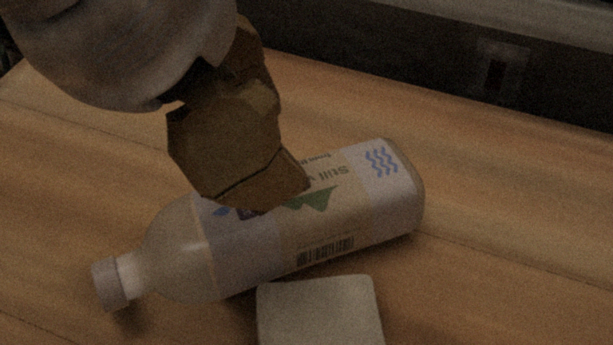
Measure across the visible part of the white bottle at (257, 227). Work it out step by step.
Real size ≈ 19.4 cm
Edge pixels: (119, 274), (418, 174)
Size in pixels = √((418 - 119)² + (274 - 174)²) = 315 px
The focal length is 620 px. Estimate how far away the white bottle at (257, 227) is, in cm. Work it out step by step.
Distance = focal length × real size / size in pixels = 620 × 19.4 / 315 = 38.2 cm
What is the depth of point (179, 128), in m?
0.273
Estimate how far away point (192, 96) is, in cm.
26.5
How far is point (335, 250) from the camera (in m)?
0.403
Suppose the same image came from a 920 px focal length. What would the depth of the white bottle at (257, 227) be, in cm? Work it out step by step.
Distance = focal length × real size / size in pixels = 920 × 19.4 / 315 = 56.7 cm
